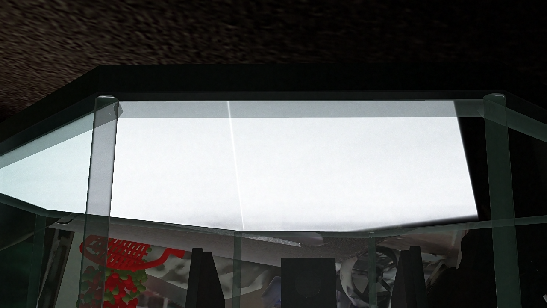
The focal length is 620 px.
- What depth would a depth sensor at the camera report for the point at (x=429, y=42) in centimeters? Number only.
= 13.0
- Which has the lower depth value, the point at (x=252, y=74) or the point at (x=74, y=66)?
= point at (x=252, y=74)
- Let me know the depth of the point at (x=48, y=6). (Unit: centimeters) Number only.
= 14.5
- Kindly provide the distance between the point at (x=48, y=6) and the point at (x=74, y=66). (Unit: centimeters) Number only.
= 4.6
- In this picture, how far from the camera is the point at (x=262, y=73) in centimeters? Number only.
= 7.3
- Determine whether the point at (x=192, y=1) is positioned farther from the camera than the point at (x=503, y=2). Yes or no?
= Yes.
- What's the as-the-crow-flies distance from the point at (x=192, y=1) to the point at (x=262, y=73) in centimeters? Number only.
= 6.3
